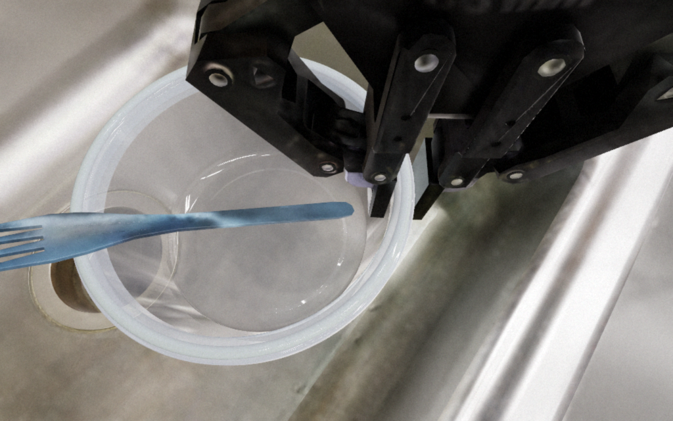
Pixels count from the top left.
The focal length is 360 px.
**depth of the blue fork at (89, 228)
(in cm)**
around 14.0 centimeters

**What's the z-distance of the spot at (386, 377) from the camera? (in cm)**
around 23.6 centimeters

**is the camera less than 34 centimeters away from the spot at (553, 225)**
yep

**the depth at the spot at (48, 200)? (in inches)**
around 12.1 inches

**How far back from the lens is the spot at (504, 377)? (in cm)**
around 13.3 centimeters

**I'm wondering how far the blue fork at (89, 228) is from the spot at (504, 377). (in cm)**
around 16.6 centimeters

